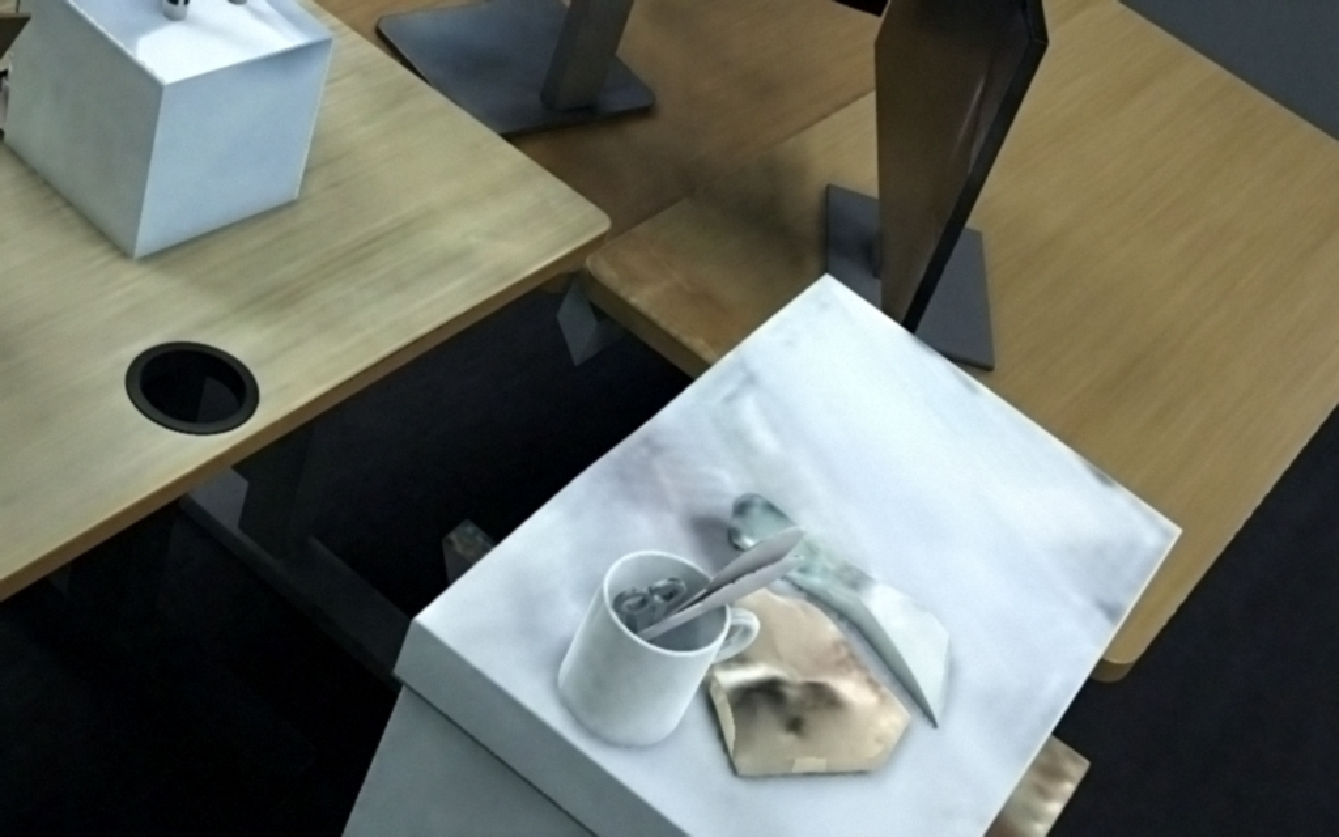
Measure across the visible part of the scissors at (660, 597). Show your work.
Real size ≈ 3.4 cm
Edges: (624, 614), (684, 587)
Size in pixels = √((684 - 624)² + (614 - 587)²) = 66 px
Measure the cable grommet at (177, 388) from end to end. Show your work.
Real size ≈ 9.3 cm
Edges: (125, 388), (258, 388)
Size in pixels = 258 - 125 = 133 px
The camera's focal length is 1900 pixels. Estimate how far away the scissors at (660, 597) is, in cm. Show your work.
Depth = focal length × real size / size in pixels = 1900 × 3.4 / 66 = 97.9 cm
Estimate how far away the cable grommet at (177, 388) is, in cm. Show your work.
Depth = focal length × real size / size in pixels = 1900 × 9.3 / 133 = 132.9 cm
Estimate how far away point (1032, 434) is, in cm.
134.3
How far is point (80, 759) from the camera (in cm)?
205.4
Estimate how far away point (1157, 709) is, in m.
2.662
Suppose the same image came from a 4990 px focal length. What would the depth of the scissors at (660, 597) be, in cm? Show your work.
Depth = focal length × real size / size in pixels = 4990 × 3.4 / 66 = 257.1 cm
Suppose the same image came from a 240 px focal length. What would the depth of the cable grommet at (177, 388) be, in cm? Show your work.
Depth = focal length × real size / size in pixels = 240 × 9.3 / 133 = 16.8 cm
